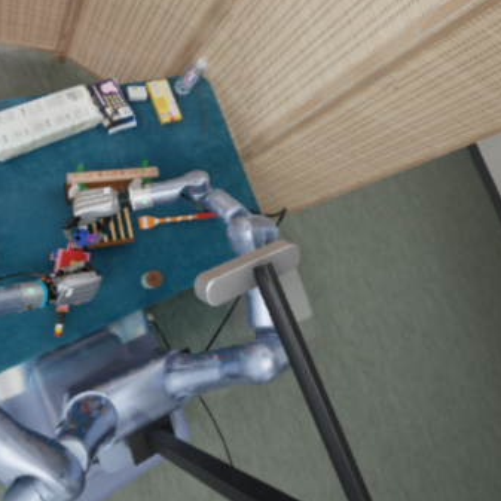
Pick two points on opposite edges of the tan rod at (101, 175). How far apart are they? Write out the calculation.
Actual size ~ 24.9 cm
Opposite edges: (67, 178), (158, 172)
Size in the image = sqrt((158 - 67)**2 + (178 - 172)**2) = 91 px
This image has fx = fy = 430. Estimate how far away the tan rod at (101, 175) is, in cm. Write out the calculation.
Distance from the camera = focal length * actual size / size in the image = 430 * 24.9 / 91 = 117.7 cm
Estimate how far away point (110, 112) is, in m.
1.37
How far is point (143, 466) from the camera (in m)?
1.54
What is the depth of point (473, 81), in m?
1.09
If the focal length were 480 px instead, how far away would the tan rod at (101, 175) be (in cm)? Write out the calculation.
Distance from the camera = focal length * actual size / size in the image = 480 * 24.9 / 91 = 131.3 cm
